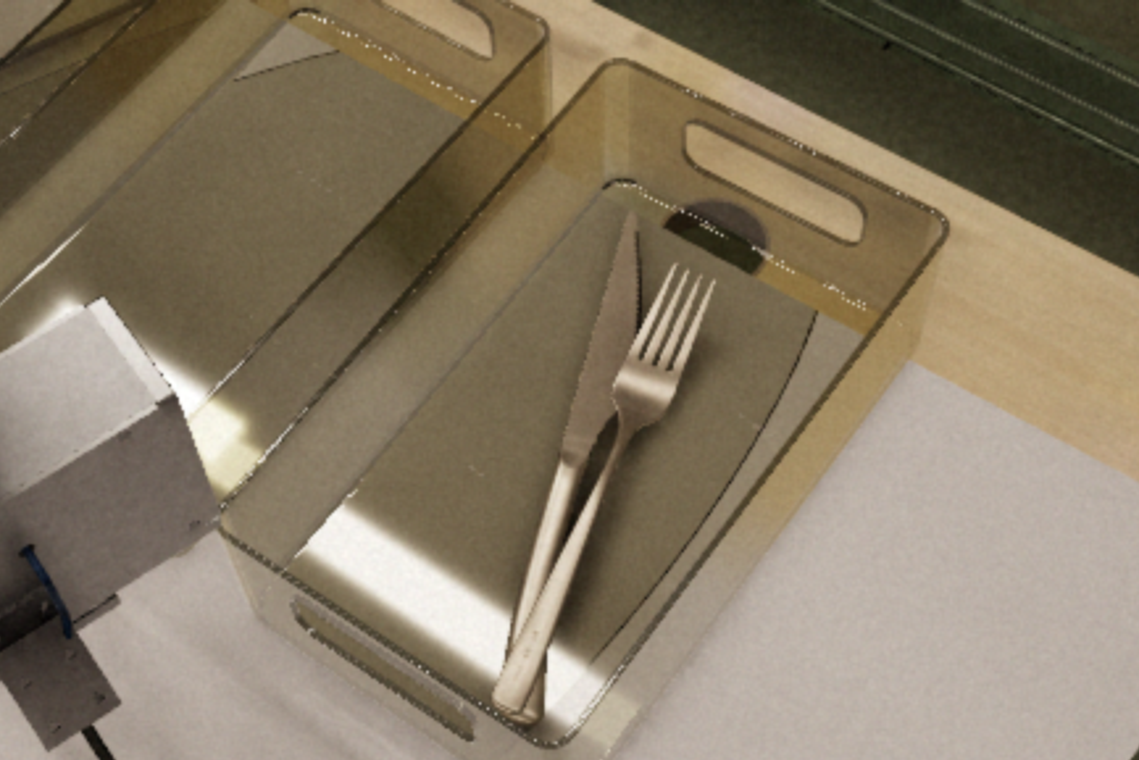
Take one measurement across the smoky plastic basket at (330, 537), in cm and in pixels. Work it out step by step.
Real size ≈ 27.2 cm
Opposite edges: (368, 698), (782, 134)
Size in the image = √((782 - 368)² + (698 - 134)²) = 700 px
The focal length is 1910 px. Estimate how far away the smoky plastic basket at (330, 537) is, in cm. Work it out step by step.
Depth = focal length · real size / size in the image = 1910 · 27.2 / 700 = 74.2 cm
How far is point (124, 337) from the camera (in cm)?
55.1
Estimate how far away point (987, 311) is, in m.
0.795
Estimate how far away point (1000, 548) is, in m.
0.720
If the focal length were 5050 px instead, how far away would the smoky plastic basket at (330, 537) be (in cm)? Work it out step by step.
Depth = focal length · real size / size in the image = 5050 · 27.2 / 700 = 196.2 cm
